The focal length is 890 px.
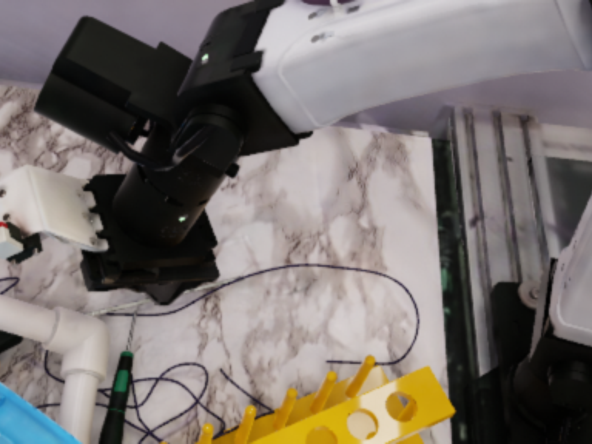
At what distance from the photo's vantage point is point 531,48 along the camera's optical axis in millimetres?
410

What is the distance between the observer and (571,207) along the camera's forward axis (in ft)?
2.832

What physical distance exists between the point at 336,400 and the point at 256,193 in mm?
211

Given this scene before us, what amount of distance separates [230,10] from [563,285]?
272 millimetres

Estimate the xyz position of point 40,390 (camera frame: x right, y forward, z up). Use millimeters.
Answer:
(-196, 685, -130)

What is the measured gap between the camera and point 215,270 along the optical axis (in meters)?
0.656

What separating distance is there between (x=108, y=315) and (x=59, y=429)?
0.164 metres

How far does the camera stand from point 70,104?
1.756 feet

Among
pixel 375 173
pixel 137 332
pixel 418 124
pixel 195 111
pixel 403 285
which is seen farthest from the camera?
pixel 418 124

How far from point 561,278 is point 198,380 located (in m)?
0.296

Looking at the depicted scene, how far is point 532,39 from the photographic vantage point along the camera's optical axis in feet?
1.327

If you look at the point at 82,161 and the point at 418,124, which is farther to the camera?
the point at 418,124

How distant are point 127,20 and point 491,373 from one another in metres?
0.450

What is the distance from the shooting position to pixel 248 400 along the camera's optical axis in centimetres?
70.9

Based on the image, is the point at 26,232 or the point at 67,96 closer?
the point at 67,96

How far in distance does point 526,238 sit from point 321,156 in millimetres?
207

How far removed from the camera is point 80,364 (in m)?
0.663

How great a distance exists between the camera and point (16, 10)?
81.0 centimetres

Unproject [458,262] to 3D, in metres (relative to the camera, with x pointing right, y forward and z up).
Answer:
(0.150, 0.825, -0.038)

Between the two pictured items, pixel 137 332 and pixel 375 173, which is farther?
pixel 375 173

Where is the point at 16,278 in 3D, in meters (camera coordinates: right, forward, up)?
(-0.229, 0.728, -0.046)

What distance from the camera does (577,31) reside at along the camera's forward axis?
38.8 cm

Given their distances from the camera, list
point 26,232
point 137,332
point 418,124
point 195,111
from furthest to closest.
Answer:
point 418,124
point 137,332
point 26,232
point 195,111
